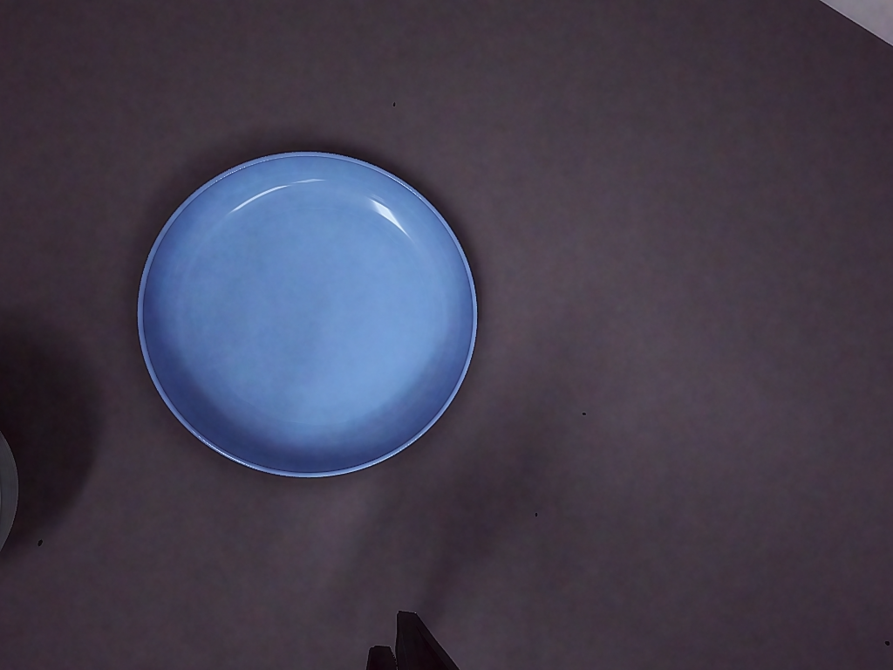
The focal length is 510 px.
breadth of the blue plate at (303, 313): 20.1 cm
